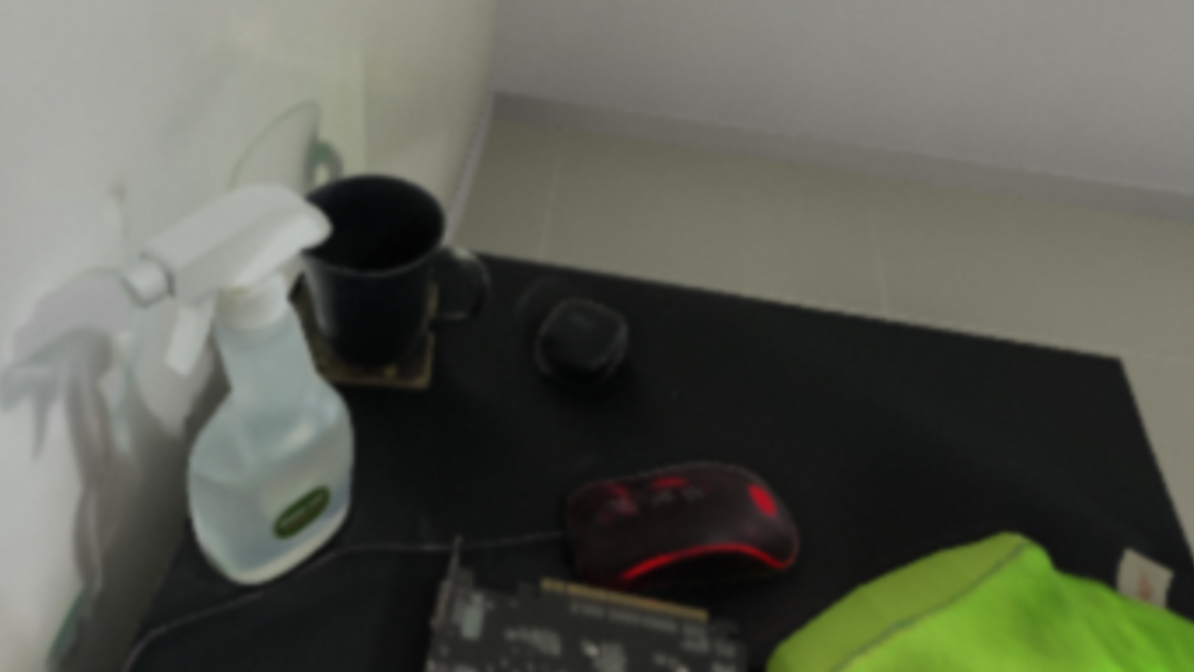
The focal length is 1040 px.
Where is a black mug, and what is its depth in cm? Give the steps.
Pixel: (365, 215)
Endpoints: (332, 179), (419, 333)
Apparent size = √((419 - 332)² + (333 - 179)²) = 177 px
Physical size ≈ 11.4 cm
Depth = focal length × physical size / apparent size = 1040 × 11.4 / 177 = 67.0 cm
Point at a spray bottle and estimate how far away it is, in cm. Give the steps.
Pixel: (281, 407)
Endpoints: (196, 442), (353, 442)
Apparent size = 353 - 196 = 157 px
Physical size ≈ 8.2 cm
Depth = focal length × physical size / apparent size = 1040 × 8.2 / 157 = 54.3 cm
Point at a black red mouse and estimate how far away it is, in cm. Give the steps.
Pixel: (716, 533)
Endpoints: (570, 541), (787, 512)
Apparent size = √((787 - 570)² + (541 - 512)²) = 219 px
Physical size ≈ 12.7 cm
Depth = focal length × physical size / apparent size = 1040 × 12.7 / 219 = 60.3 cm
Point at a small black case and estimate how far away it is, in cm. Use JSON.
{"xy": [575, 351], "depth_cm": 67.2}
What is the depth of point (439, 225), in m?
0.647
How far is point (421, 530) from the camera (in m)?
0.600
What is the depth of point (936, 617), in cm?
52.6
